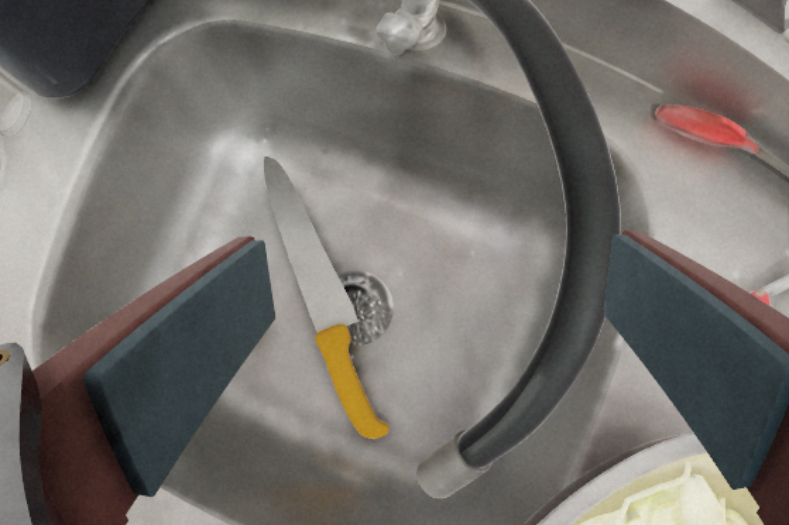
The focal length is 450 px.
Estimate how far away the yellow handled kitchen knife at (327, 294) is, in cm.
55.5
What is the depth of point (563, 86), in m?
0.16
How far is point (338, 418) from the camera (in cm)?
55.1
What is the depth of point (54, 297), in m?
0.35
